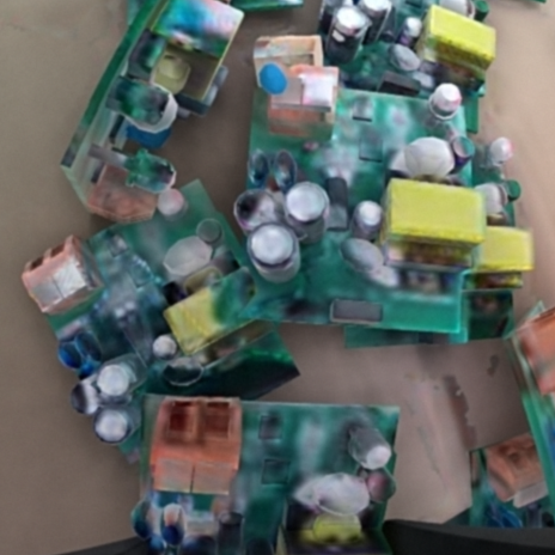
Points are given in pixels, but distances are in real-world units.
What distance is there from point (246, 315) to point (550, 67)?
112 mm

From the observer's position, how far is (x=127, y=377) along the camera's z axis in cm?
8.0

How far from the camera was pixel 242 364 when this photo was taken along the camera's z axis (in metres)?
0.10

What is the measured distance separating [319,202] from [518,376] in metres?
0.04

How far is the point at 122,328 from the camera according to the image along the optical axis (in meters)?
0.09

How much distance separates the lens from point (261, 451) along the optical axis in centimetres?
7.4

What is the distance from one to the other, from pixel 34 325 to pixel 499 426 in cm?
11.3

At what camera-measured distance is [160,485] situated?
6.0 cm

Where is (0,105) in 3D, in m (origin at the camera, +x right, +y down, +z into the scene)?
(-0.069, -0.044, 0.097)

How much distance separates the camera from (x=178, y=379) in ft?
0.29

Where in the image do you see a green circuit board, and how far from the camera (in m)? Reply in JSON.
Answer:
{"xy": [263, 530], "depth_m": 0.075}

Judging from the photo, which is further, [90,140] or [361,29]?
[361,29]

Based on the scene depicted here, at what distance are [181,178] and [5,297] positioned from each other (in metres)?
0.05

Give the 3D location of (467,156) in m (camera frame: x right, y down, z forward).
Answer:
(0.035, -0.023, 0.079)

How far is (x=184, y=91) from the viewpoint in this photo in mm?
75

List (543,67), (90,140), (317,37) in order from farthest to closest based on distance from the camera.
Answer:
(543,67) → (317,37) → (90,140)

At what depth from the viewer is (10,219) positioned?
0.313ft

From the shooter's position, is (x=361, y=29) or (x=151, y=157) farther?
(x=361, y=29)
